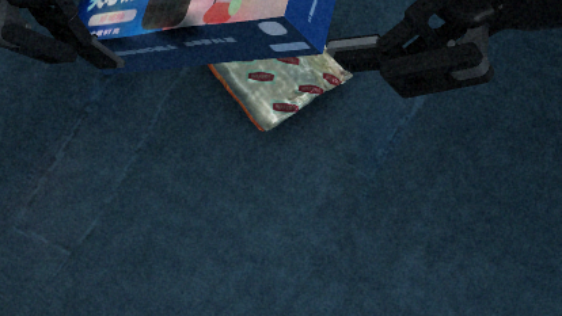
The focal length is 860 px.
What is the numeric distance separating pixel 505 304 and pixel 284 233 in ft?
0.679

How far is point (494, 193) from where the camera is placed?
0.791m

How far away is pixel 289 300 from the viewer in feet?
2.478

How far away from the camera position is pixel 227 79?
0.784 m

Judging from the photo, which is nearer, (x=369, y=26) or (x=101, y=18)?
(x=101, y=18)

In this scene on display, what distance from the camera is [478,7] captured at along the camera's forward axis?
0.467m

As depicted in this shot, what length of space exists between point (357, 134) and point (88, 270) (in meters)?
0.275

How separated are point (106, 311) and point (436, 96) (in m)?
0.365

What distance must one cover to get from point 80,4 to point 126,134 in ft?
0.533

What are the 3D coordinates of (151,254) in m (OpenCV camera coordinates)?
(-0.115, 0.086, 0.770)

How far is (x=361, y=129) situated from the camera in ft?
2.672

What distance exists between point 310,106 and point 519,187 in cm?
21.1

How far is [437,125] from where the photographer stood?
81.6 centimetres

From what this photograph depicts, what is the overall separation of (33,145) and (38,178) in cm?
3.3

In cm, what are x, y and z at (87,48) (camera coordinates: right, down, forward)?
(-14.4, -8.2, 64.7)

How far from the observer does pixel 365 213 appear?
0.784 metres

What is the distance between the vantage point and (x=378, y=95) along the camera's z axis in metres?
0.827

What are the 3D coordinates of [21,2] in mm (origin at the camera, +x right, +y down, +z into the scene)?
(-178, -107, 599)

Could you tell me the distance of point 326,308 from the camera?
0.753m
